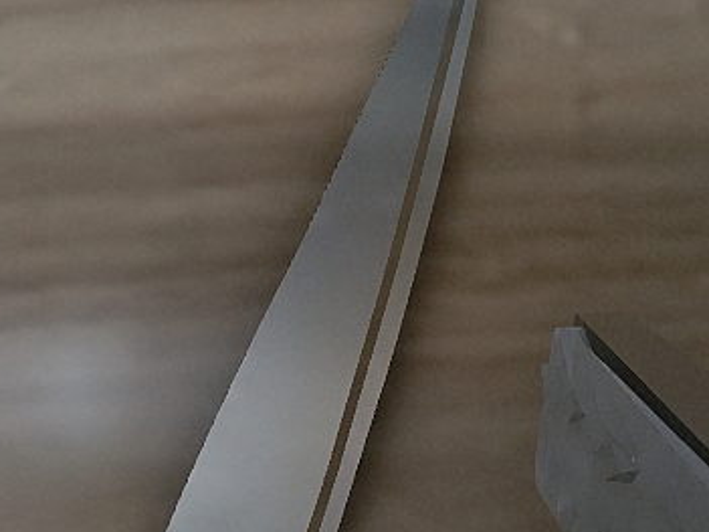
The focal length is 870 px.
Operator: What is the depth value of the spot at (x=501, y=441)?
Robot: 4.2 in
Operator: What distance separates the grey scissors @ (x=364, y=255) from the camera?
Robot: 3.8 in
Operator: Depth of the spot at (x=392, y=259) from the viewer?
Robot: 3.8 in
Operator: what depth is the spot at (x=386, y=160) at
Robot: 3.8 in
Operator: How far is the spot at (x=588, y=122) from where the picture was taken?
Robot: 4.2 in
Operator: From this vantage point, how far off is the spot at (x=334, y=33)?
Robot: 4.0 in
